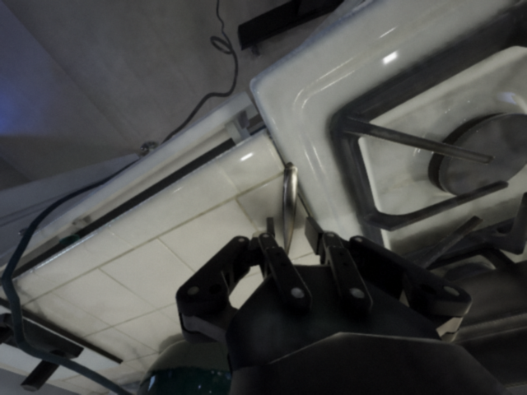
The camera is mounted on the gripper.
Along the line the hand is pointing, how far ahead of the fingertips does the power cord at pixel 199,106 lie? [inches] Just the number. 10.6
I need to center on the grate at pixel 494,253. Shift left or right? right
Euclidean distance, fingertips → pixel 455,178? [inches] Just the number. 7.1
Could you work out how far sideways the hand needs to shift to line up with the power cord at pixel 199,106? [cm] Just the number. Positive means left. +18.1
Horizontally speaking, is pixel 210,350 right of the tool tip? no
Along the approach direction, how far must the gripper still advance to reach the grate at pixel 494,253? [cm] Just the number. 0.9
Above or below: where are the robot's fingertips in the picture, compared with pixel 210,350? above
